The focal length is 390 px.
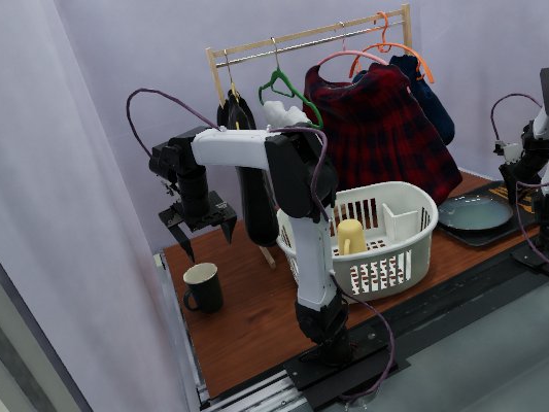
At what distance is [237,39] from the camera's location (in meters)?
1.265

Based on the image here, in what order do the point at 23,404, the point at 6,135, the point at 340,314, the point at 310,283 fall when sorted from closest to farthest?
the point at 23,404, the point at 6,135, the point at 310,283, the point at 340,314

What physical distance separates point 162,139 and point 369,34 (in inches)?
32.86

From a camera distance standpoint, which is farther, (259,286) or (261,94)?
(261,94)

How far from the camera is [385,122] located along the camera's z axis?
3.611ft

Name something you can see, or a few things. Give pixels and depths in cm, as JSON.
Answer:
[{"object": "white dish drainer", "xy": [404, 198], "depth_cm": 109.9}, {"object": "clothes rack", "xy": [315, 32], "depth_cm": 108.5}, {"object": "blue grey plate", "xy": [494, 216], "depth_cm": 111.7}, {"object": "orange hanger", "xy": [393, 44], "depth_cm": 111.5}, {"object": "black garment", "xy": [261, 221], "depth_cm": 91.6}]

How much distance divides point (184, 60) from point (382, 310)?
0.934 m

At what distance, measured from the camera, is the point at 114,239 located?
0.665 m

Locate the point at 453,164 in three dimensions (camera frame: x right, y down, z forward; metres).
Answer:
(0.486, -0.113, 1.050)

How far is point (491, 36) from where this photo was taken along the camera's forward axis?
1.231 meters

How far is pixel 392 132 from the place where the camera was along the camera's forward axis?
1095 millimetres

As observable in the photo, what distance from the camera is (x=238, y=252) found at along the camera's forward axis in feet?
4.131

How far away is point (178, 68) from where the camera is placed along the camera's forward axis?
48.42 inches

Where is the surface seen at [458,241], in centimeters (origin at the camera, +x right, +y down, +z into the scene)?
(50.8, 9.8, 106.6)

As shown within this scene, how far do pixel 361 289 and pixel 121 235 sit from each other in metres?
0.530

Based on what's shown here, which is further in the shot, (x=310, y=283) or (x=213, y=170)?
(x=213, y=170)

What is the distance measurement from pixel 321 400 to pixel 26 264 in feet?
1.933

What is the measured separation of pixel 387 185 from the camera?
111.2cm
